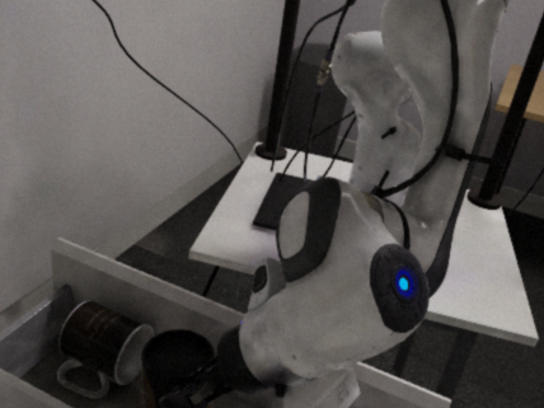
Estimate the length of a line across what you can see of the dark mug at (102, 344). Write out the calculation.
True span ≈ 11.7 cm
Endpoints: (82, 393), (117, 311)
Span in the image = √((117 - 82)² + (393 - 311)²) = 89 px
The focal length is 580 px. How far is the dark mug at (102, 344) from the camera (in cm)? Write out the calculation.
Depth = focal length × true span / span in the image = 580 × 11.7 / 89 = 76.2 cm
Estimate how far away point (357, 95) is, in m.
0.939
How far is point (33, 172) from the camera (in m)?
1.666
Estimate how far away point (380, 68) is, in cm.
90.2
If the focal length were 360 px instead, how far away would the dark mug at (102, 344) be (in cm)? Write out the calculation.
Depth = focal length × true span / span in the image = 360 × 11.7 / 89 = 47.3 cm
